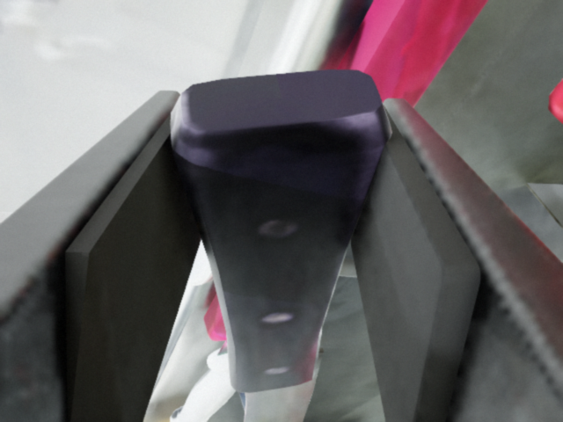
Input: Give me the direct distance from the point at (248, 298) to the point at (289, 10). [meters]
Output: 0.153 meters.
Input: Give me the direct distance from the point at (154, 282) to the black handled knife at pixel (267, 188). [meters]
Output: 0.020 meters.
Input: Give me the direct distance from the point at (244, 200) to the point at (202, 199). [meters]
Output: 0.006 meters.
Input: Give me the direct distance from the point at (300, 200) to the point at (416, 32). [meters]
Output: 0.153 meters.
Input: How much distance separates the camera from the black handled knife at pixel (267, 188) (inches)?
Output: 2.8 inches.
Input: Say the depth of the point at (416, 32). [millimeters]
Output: 200 millimeters.
